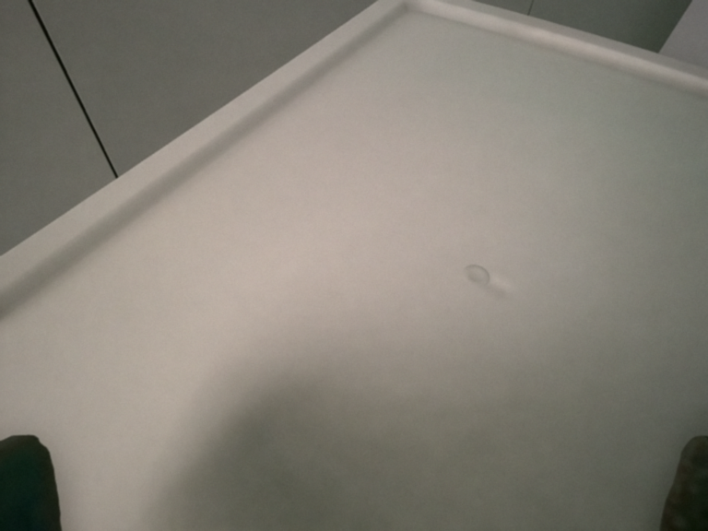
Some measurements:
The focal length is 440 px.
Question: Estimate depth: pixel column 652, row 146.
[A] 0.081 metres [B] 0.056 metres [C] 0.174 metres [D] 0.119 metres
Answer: C

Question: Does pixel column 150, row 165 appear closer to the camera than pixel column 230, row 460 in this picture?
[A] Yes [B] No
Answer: B

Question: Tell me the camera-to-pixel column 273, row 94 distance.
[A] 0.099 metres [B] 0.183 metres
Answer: B

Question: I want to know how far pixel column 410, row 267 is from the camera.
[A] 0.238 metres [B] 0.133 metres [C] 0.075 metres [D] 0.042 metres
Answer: B

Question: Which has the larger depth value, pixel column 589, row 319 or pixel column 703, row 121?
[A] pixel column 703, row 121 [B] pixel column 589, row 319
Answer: A

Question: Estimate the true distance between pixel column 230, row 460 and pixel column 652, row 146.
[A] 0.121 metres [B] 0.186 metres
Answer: B

